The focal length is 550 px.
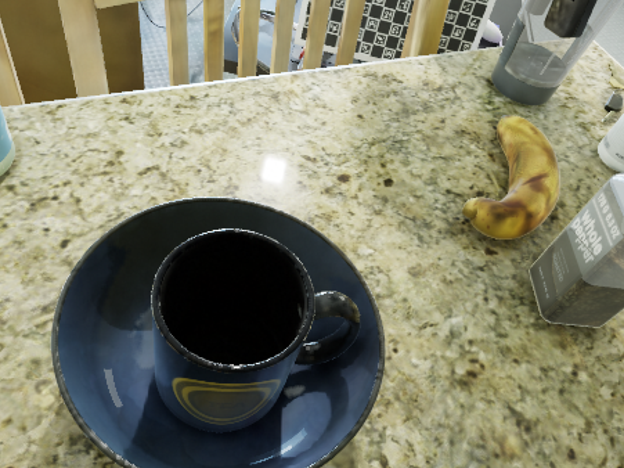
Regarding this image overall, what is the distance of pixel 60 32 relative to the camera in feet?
4.180

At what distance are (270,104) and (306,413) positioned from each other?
0.999ft

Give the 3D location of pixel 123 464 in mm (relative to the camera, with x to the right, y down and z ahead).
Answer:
(-89, 108, 256)

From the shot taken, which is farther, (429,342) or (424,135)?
(424,135)

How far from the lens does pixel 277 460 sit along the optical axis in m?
0.317

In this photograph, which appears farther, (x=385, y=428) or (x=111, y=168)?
(x=111, y=168)

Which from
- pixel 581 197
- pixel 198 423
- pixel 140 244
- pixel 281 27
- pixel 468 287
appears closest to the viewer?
pixel 198 423

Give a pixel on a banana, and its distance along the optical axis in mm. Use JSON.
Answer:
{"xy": [518, 213], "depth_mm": 455}

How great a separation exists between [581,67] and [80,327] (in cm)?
63.9

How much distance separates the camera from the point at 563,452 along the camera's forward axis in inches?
14.63

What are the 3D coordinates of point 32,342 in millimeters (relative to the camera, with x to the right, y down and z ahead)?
(-181, 70, 352)

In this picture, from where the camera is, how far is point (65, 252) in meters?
0.395

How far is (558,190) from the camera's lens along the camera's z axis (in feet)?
1.601

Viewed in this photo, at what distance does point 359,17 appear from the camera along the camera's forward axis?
70.1cm

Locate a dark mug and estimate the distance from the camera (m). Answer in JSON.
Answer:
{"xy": [231, 290], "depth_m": 0.349}

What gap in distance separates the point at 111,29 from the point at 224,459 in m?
1.258

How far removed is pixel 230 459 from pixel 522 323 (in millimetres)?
247

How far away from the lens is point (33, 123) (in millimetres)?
462

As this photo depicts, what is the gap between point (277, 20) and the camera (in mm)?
675
